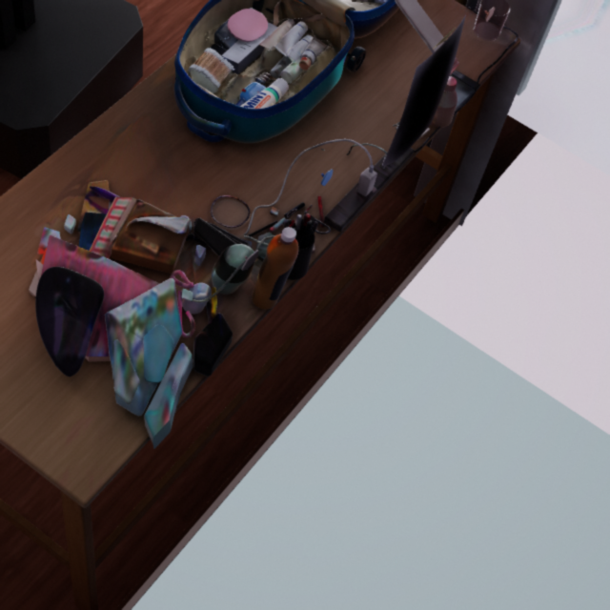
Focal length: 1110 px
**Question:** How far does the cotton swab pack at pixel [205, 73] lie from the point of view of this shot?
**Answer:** approx. 2.46 m

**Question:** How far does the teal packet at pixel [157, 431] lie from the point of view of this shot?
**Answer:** approx. 2.00 m

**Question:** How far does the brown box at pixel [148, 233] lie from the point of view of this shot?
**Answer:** approx. 2.23 m

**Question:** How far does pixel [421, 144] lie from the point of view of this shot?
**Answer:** approx. 2.53 m

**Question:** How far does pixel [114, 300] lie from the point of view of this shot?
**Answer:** approx. 2.14 m

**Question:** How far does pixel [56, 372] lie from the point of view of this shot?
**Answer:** approx. 2.09 m

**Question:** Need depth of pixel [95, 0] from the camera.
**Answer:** approx. 3.35 m

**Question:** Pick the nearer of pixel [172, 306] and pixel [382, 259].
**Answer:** pixel [172, 306]

